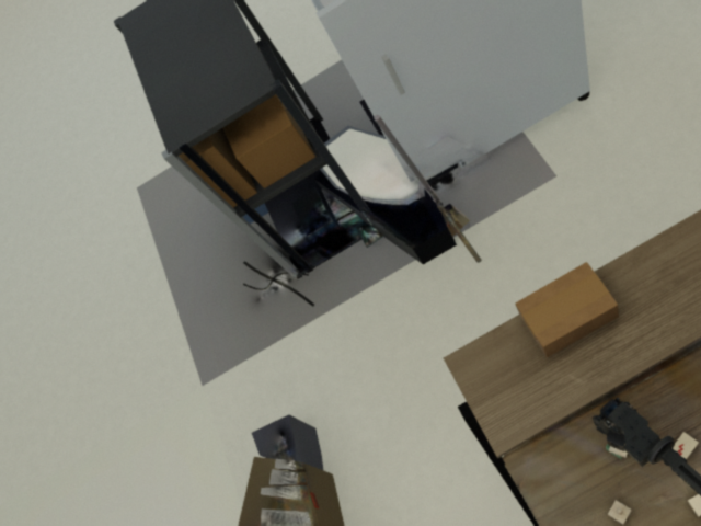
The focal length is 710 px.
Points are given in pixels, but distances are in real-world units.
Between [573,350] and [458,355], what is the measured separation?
0.21 meters

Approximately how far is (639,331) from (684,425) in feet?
0.66

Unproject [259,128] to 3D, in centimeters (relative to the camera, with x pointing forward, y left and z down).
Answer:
(184.9, 23.7, -34.7)

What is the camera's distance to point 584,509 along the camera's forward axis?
1277 mm

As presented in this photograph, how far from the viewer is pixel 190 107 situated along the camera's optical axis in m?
1.74

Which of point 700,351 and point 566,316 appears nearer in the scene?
point 566,316

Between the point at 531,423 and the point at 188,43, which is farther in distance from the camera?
the point at 188,43

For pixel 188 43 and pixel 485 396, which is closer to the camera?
pixel 485 396

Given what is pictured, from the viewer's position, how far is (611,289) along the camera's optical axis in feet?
4.22

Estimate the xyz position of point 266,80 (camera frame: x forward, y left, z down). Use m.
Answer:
(1.684, 0.197, -0.430)

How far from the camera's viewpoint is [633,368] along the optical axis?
48.01 inches

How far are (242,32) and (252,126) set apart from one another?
234 millimetres

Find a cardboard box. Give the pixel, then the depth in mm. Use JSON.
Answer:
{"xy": [567, 319], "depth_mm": 1229}

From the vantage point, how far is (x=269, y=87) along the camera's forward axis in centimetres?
167.1

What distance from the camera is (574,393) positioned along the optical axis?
1.24 meters

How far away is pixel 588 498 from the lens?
4.206ft

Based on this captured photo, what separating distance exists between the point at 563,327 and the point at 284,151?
94.6 centimetres

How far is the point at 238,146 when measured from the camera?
1850 mm
